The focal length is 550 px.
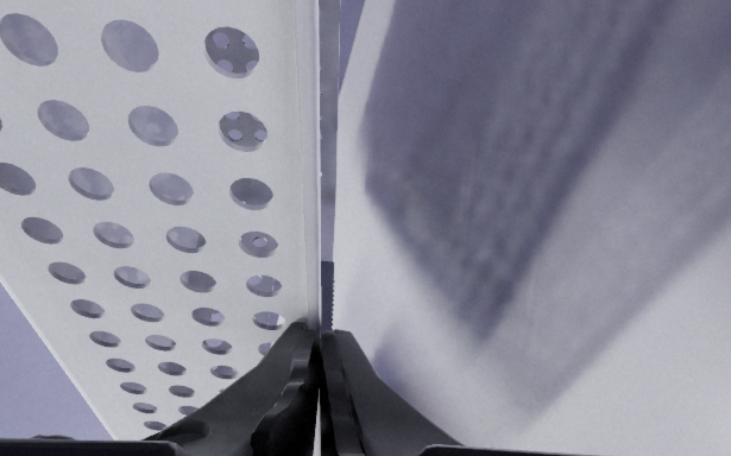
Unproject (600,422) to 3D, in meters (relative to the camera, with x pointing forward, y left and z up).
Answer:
(0.224, -0.095, -0.080)

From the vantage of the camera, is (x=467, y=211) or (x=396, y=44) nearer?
(x=467, y=211)

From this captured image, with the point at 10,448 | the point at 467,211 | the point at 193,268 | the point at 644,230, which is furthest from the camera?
the point at 467,211

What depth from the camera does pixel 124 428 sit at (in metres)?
0.20

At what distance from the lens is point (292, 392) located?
82 mm

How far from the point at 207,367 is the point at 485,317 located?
0.17 metres

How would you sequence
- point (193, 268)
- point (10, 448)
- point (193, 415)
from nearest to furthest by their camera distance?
point (10, 448) → point (193, 415) → point (193, 268)

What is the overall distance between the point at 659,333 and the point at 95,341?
18.8cm

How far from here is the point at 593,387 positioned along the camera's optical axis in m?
0.23

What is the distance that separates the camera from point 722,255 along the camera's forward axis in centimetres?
18.1

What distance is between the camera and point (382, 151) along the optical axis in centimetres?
36.7

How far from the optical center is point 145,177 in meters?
0.11

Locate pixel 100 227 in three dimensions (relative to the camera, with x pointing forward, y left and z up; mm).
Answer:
(193, 95, 0)

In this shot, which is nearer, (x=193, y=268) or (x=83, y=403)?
(x=193, y=268)

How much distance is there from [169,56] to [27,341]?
1.709 feet

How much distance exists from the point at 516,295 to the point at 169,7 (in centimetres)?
21.6

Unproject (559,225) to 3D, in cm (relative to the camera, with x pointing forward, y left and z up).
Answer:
(23.9, -8.1, 0.0)

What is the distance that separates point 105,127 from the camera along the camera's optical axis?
0.10 metres

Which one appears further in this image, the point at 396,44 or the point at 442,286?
the point at 396,44

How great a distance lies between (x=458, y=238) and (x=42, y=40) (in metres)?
0.21

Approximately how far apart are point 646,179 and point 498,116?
8.2 cm

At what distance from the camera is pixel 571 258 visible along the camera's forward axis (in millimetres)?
234

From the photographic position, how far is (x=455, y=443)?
7.8 centimetres
